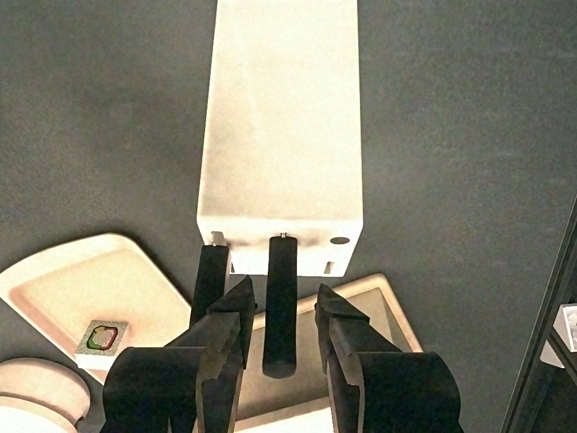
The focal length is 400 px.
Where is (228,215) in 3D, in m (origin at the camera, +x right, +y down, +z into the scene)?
(-0.023, -0.001, 0.153)

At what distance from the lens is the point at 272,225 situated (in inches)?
6.05

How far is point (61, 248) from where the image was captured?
31.5cm

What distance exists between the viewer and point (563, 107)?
261 mm

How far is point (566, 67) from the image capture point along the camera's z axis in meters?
0.247

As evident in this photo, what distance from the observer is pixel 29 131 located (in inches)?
10.78

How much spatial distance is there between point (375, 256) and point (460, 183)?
89mm

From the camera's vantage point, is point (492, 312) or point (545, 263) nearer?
point (545, 263)

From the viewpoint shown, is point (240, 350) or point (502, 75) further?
point (502, 75)

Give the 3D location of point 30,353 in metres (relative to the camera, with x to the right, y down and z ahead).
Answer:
(-0.269, 0.142, 0.412)

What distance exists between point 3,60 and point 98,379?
12.50 inches

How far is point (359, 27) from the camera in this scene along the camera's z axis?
235 mm

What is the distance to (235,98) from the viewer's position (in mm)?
174

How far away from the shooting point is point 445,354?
0.408 metres

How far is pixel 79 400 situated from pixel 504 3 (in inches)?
19.78

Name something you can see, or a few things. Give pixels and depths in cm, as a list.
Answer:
- kitchen knife (284, 268): 15.3 cm

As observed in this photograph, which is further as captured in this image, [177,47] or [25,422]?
[25,422]

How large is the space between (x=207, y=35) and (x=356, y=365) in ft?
0.708
